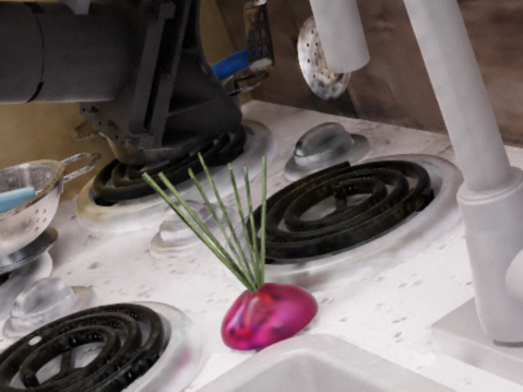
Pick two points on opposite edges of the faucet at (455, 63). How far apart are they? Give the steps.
Real span ~ 1.8 cm
Endpoints: (429, 74), (474, 57)
Span in the image = sqrt((474 - 429)**2 + (74 - 57)**2) = 48 px
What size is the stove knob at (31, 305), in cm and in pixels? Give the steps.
Real span ~ 3.5 cm
Endpoints: (9, 317), (69, 287)
Span in the image = sqrt((69 - 9)**2 + (317 - 287)**2) = 67 px
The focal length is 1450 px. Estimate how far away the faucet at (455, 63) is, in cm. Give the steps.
Distance = focal length * real span / span in the image = 1450 * 1.8 / 48 = 54.4 cm
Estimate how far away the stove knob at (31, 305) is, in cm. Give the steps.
Distance = focal length * real span / span in the image = 1450 * 3.5 / 67 = 75.7 cm
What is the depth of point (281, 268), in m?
0.716
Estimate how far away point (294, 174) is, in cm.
85.8
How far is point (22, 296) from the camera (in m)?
0.777
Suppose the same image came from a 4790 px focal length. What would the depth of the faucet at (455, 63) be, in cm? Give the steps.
Distance = focal length * real span / span in the image = 4790 * 1.8 / 48 = 179.6 cm
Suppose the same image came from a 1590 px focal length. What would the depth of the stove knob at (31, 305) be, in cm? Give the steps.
Distance = focal length * real span / span in the image = 1590 * 3.5 / 67 = 83.1 cm
